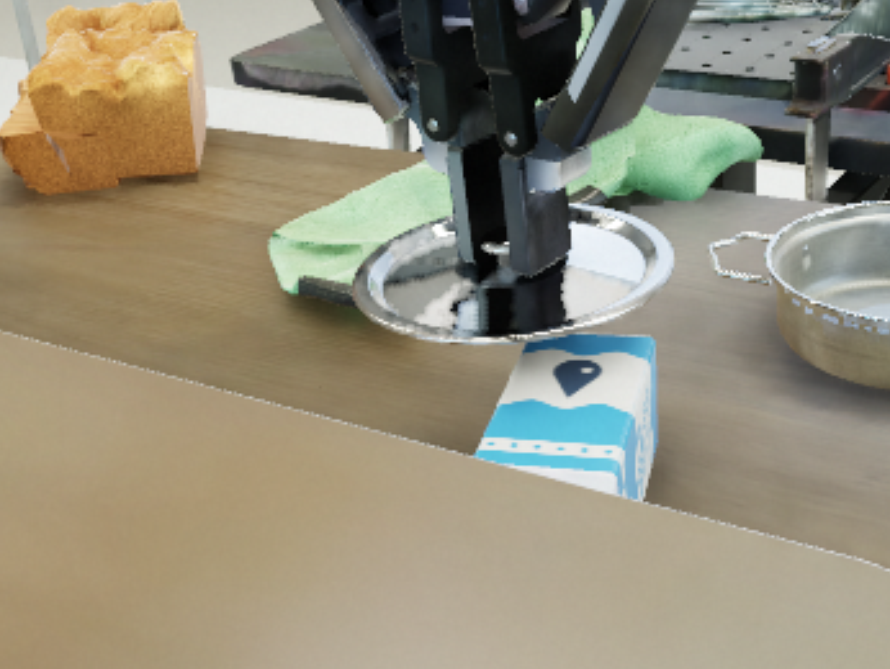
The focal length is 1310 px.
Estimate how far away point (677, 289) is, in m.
0.512
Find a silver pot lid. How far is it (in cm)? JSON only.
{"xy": [461, 299], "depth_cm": 38.6}
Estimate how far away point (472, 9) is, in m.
0.350
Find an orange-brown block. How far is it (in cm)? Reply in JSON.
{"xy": [86, 129], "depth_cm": 66.6}
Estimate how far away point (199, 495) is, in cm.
18.4
